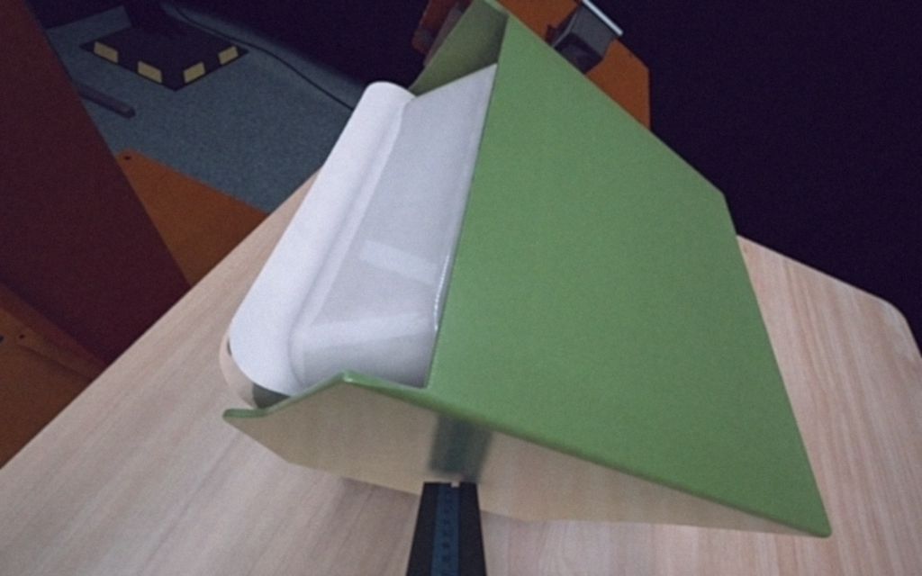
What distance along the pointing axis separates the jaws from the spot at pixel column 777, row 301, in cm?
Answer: About 26.5 centimetres
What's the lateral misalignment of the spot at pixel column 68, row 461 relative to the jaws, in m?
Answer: Left: 0.189 metres
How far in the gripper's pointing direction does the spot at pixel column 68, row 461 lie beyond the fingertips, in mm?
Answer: About 63 millimetres
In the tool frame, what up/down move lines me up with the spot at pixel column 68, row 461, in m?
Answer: Down: 0.021 metres
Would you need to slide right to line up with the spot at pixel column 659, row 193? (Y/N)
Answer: Y
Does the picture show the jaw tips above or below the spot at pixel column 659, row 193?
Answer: Below
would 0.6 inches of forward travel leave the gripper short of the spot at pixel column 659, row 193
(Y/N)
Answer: Y
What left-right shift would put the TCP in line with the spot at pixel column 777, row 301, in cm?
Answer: Right: 31.7 centimetres
